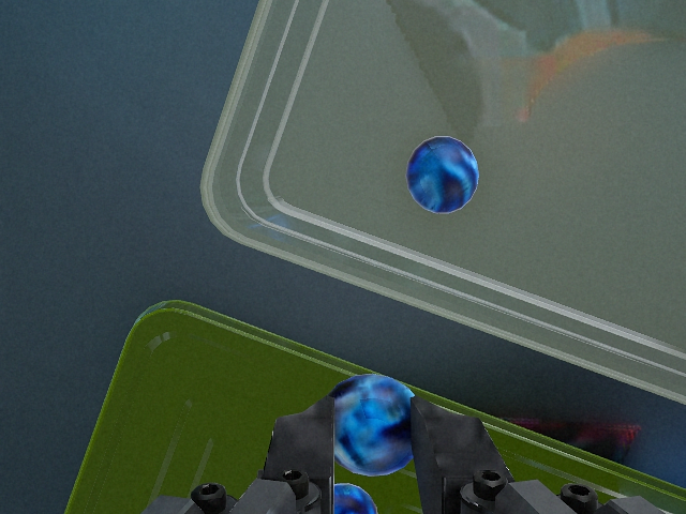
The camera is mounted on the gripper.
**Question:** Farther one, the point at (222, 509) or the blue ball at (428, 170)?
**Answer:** The blue ball at (428, 170)

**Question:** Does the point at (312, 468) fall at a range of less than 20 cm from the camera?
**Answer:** Yes

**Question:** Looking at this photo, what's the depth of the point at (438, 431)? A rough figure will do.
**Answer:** 12 cm

